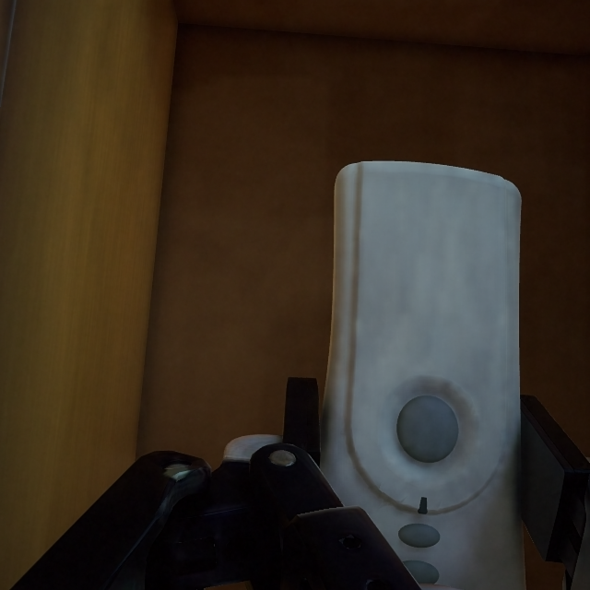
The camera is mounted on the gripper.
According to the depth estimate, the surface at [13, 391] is 13.9 cm from the camera.
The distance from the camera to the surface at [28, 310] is 14.4 cm.
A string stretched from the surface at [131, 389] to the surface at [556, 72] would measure 24.5 cm.
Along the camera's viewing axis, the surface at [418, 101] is 31.0 cm out.
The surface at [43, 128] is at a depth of 14.6 cm.
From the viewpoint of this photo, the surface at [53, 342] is 16.3 cm away.
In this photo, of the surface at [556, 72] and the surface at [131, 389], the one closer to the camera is the surface at [131, 389].
